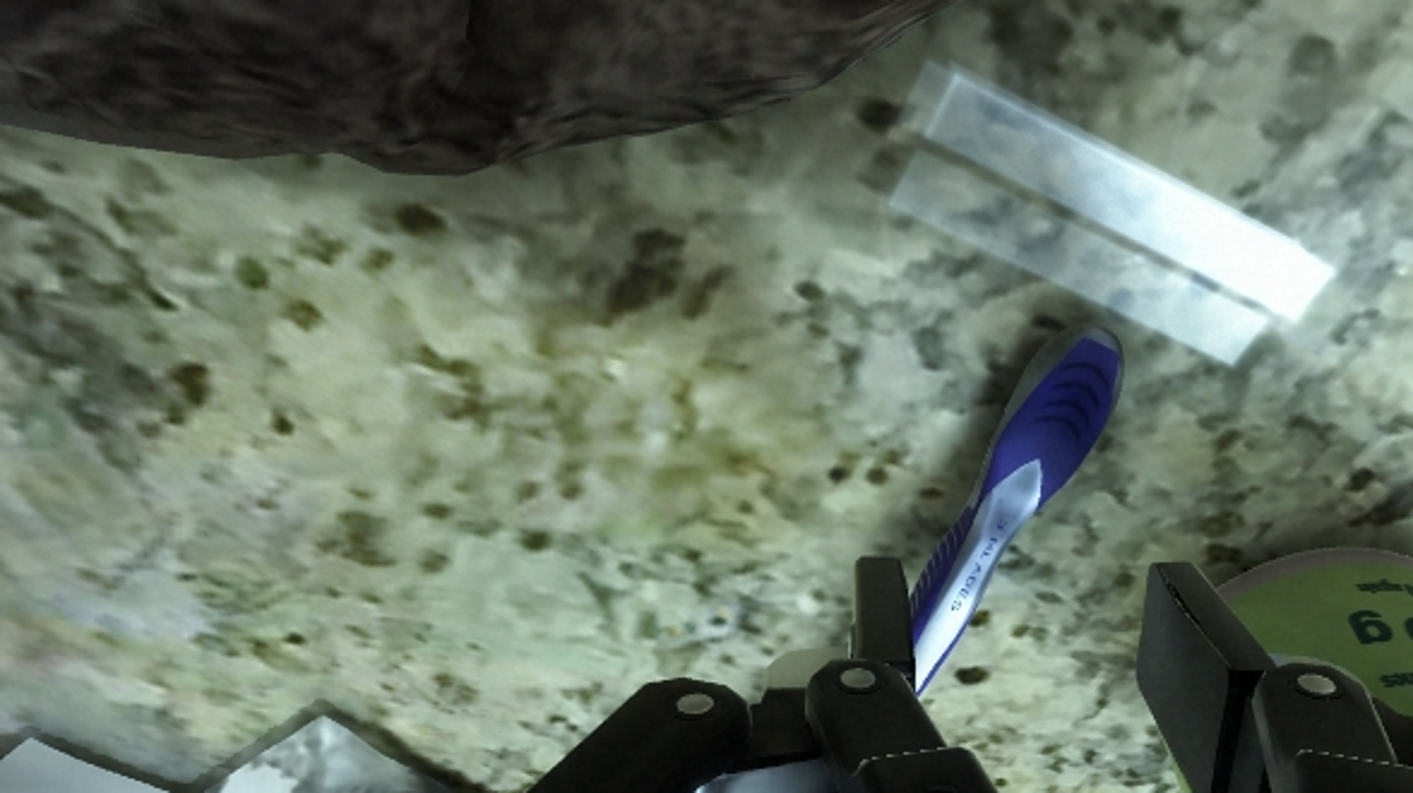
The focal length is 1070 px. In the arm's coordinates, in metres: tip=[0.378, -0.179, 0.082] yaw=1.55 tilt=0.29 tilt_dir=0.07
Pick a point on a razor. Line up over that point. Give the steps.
Razor: at (1092, 361)
Where the gripper would land: (997, 513)
Offset right in the image: about 0.014 m
Offset up in the image: about 0.025 m
Image right, in the arm's axes = (cos(yaw), sin(yaw)) = (cos(1.55), sin(1.55)) = (0.021, 1.000)
Image up, in the arm's axes = (-sin(yaw), cos(yaw)) = (-1.000, 0.021)
Move = offset right * image right + offset up * image up = 0.014 * (0.021, 1.000) + 0.025 * (-1.000, 0.021) = (-0.025, 0.015) m
Target = tip + move = (0.378, -0.179) + (-0.025, 0.015) = (0.353, -0.164) m
Length of the move = sqrt((-0.025)^2 + 0.015^2) = 0.029 m
Lined up to begin with (within 0.02 m)? 0.029 >= 0.02, so no
